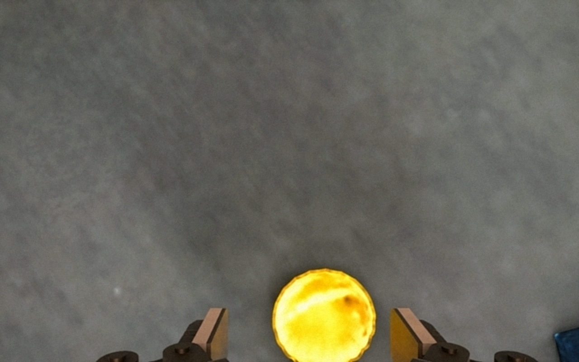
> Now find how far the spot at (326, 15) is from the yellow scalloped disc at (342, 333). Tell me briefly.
The yellow scalloped disc at (342, 333) and the spot at (326, 15) are 161 millimetres apart.
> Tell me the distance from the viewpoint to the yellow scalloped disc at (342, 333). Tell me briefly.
The camera is separated from the yellow scalloped disc at (342, 333) by 215 millimetres.
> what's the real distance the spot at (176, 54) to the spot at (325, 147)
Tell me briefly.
Going straight from the spot at (176, 54) to the spot at (325, 147) covers 89 millimetres.
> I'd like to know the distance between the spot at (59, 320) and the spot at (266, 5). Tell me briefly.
As the crow flies, the spot at (59, 320) to the spot at (266, 5) is 194 millimetres.
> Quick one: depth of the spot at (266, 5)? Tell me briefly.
The spot at (266, 5) is at a depth of 216 millimetres.
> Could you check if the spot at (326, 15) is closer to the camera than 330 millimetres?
Yes
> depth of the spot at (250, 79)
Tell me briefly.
From the lens, the spot at (250, 79) is about 218 millimetres away.
